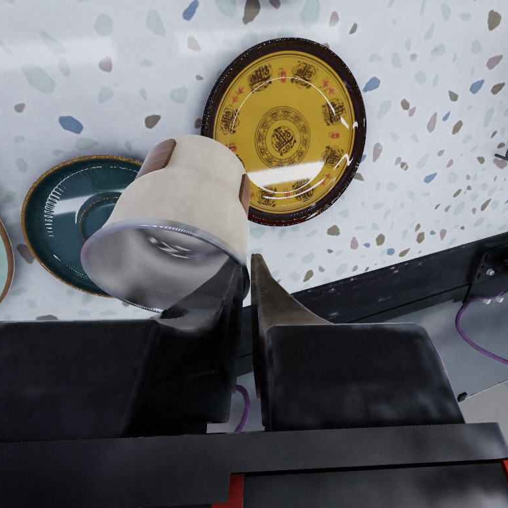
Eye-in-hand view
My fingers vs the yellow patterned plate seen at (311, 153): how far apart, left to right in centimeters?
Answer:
Probably 5.9 cm to the right.
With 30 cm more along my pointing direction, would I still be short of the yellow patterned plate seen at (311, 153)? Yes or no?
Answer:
no
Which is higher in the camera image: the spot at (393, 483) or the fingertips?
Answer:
In the camera image, the fingertips appear higher than the spot at (393, 483).
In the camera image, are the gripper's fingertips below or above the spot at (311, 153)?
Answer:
In the camera image, the gripper's fingertips are below the spot at (311, 153).
